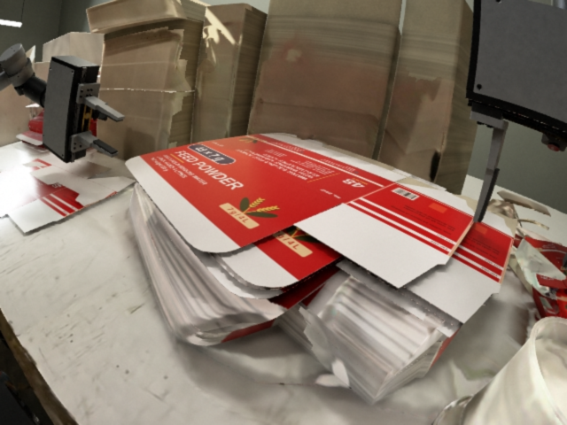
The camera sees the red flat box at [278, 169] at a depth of 27 cm.
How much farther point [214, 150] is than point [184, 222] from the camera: 15 cm.
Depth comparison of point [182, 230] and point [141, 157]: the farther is point [141, 157].
